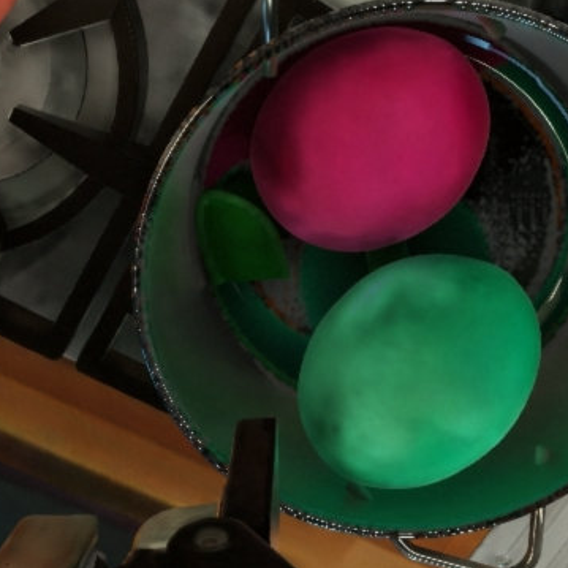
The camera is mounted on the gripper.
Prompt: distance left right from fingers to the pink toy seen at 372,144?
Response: left: 1.5 cm

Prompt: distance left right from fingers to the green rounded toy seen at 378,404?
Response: left: 1.5 cm

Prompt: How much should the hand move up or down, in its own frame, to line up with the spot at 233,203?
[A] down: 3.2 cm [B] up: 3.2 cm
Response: B

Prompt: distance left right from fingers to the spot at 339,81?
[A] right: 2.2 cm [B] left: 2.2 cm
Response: B

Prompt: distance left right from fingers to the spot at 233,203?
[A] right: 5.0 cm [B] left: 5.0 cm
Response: B

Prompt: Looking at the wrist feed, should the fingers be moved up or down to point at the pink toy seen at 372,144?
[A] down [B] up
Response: B

